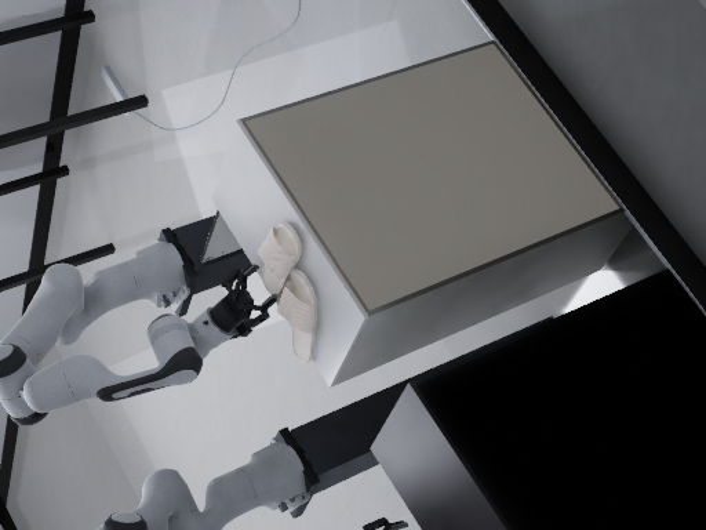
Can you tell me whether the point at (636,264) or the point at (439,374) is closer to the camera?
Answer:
the point at (439,374)
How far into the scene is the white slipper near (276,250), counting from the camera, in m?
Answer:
3.30 meters
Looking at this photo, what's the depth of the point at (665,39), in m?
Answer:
3.35 meters
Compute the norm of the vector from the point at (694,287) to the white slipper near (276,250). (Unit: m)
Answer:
1.01 meters
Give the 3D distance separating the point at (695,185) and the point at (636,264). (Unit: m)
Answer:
0.34 meters
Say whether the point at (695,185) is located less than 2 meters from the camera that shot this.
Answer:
no
